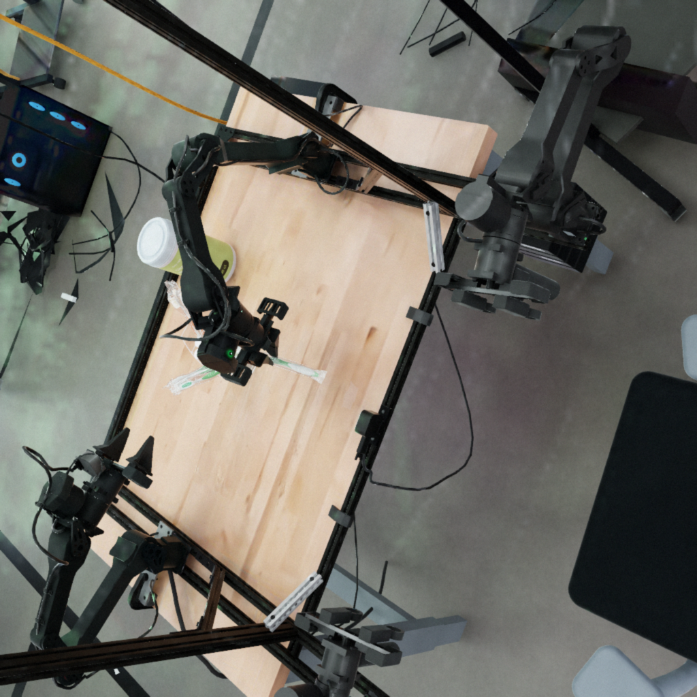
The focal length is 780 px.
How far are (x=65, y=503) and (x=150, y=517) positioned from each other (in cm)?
36.4

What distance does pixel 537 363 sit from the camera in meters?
2.217

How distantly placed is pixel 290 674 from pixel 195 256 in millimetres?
911

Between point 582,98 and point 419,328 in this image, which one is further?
point 419,328

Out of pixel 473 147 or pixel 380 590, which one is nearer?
pixel 473 147

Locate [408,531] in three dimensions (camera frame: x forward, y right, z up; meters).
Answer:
(2.377, 0.182, -0.561)

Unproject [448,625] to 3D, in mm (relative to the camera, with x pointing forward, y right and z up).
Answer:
(2123, 272, -756)

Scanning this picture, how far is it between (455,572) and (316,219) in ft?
3.786

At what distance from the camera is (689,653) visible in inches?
54.88

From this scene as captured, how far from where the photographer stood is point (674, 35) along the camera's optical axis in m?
2.029

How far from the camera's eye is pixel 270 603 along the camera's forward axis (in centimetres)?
156.1

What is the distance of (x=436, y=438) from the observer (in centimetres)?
237.5

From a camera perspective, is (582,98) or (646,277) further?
(646,277)

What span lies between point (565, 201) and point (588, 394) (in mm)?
1038

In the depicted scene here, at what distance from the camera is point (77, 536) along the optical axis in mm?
1485

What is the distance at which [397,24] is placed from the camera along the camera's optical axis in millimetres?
2784

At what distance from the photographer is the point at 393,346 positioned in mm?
1500

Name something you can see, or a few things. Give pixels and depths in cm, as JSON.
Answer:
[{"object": "green toothbrush", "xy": [286, 365], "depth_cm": 152.4}]
